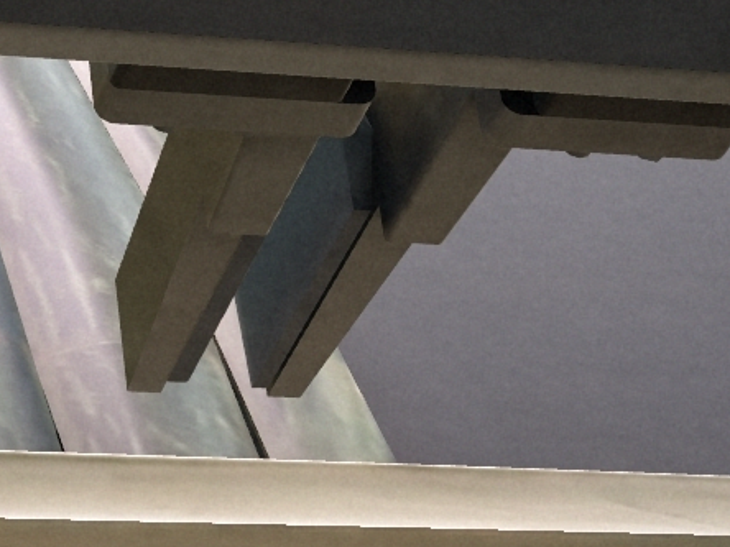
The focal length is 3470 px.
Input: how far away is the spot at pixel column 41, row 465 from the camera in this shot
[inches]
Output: 18
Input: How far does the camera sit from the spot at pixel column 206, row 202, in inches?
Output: 14
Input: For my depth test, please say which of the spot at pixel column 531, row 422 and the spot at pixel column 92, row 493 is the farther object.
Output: spot at pixel column 531, row 422
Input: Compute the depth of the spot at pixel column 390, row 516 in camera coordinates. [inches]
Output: 19
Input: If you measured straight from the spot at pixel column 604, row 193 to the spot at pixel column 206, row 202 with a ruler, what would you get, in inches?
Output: 15
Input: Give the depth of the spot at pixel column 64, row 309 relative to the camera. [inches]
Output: 22
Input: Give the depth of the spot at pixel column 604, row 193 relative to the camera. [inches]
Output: 29
